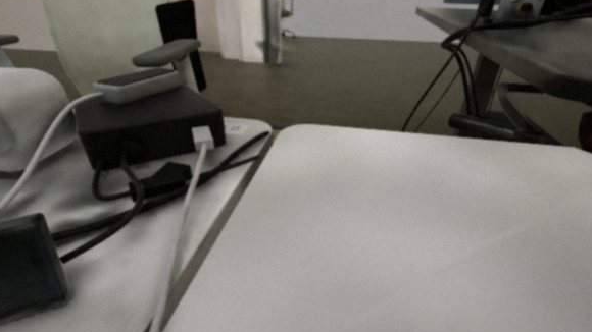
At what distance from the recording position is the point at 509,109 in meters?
0.41

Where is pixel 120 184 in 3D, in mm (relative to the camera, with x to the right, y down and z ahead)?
(-151, 17, 265)

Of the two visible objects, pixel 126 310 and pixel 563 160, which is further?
pixel 563 160

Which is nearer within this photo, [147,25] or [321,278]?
[321,278]

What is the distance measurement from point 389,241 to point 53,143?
1.026 ft

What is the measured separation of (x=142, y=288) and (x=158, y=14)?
3.745 feet

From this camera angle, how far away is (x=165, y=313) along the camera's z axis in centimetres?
17.2

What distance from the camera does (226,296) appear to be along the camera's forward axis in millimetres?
170

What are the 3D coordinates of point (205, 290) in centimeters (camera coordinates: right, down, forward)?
(-5.2, 7.2, 17.4)

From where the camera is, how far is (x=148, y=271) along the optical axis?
0.609 feet

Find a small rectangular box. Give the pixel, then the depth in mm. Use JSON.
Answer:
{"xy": [131, 89], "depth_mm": 316}

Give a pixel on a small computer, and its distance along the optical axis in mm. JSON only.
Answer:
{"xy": [181, 107], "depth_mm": 312}

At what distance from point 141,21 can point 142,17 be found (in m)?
0.01

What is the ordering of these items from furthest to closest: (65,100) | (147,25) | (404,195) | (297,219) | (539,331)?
(147,25) > (65,100) > (404,195) > (297,219) > (539,331)

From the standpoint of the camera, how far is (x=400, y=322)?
0.513 ft

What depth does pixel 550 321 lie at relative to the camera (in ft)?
0.51

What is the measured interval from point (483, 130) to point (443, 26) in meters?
0.61

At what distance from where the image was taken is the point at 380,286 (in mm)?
175

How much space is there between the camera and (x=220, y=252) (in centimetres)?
19.9
